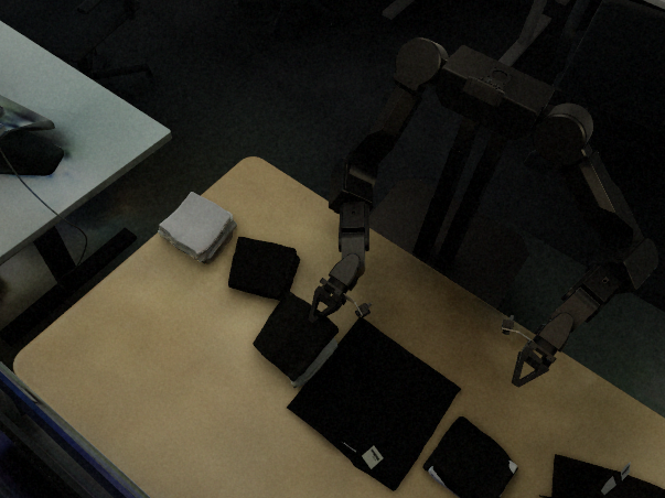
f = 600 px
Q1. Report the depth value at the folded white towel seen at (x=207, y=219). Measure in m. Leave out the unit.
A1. 1.65

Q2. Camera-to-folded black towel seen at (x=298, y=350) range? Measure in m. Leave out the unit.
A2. 1.47

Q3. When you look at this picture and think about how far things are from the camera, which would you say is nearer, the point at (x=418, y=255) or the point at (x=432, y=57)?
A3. point at (x=432, y=57)

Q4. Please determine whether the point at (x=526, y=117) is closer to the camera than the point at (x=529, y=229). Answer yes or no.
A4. Yes

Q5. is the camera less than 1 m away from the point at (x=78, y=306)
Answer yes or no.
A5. No

